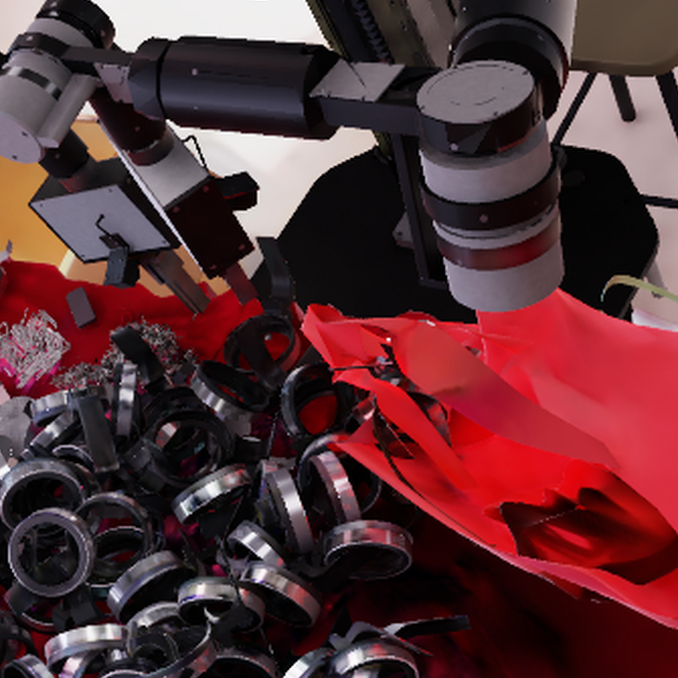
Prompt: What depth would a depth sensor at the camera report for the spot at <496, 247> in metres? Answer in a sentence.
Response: The photo places the spot at <496, 247> at a depth of 1.14 metres.

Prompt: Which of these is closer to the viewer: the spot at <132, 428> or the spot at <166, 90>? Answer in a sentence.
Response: Of the spot at <132, 428> and the spot at <166, 90>, the one in front from the camera's view is the spot at <166, 90>.

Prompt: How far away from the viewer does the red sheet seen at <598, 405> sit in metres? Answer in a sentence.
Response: The range from the camera to the red sheet seen at <598, 405> is 1.39 metres.

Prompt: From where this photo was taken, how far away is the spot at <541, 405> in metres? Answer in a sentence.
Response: The depth of the spot at <541, 405> is 1.42 metres.

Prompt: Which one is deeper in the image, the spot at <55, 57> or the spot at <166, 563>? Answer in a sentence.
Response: In this photo, of the spot at <166, 563> and the spot at <55, 57>, the more distant one is the spot at <166, 563>.

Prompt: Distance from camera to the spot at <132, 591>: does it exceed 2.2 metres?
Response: no

